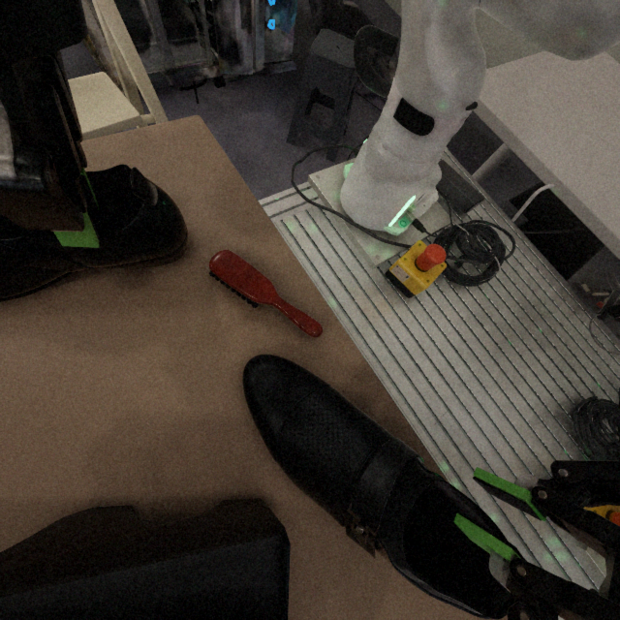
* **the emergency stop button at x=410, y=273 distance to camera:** 45.1 centimeters.
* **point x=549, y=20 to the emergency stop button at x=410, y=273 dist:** 30.0 centimeters.
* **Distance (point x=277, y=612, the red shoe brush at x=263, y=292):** 25.2 centimeters.
